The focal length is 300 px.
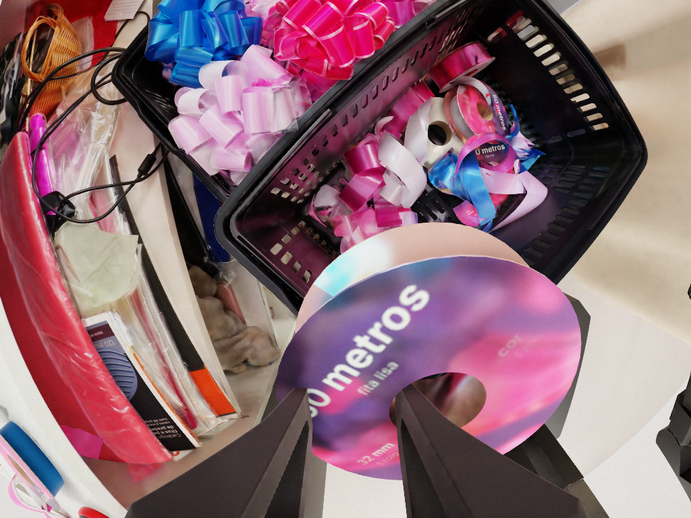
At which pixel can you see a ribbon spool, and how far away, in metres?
(523,338), 0.079 metres

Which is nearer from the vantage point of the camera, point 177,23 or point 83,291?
point 177,23

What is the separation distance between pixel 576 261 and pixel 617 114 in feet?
0.613

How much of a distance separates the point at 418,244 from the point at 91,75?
20.18 inches

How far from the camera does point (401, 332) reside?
0.080 m

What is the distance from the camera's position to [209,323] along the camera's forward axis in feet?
1.950

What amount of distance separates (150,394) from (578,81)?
0.665 meters

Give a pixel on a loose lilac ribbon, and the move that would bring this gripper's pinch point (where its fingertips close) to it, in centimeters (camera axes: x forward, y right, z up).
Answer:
(498,178), offset (28.5, 21.6, 16.3)

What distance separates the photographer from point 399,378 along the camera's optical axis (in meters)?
0.086

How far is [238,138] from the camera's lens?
24.9 cm

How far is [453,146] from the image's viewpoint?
403mm

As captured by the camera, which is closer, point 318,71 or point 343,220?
point 318,71

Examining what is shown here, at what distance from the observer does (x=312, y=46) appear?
0.209m

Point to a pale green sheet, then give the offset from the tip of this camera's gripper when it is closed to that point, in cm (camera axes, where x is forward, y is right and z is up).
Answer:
(79, 250), offset (15.7, -31.4, 5.7)

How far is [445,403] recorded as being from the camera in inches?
4.30

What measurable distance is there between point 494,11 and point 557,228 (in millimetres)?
375

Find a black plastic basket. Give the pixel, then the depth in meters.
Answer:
(536,88), 0.316 meters

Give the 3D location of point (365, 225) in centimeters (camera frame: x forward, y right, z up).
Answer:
(41.3, 2.7, 4.6)

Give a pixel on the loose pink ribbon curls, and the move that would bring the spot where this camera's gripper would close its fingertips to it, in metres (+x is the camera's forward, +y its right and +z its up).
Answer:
(361,216), offset (0.319, 0.019, 0.107)

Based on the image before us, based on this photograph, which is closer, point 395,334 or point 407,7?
point 395,334

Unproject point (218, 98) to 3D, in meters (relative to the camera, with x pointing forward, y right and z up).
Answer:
(0.199, -0.099, 0.125)

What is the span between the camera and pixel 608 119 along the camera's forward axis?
24.1cm
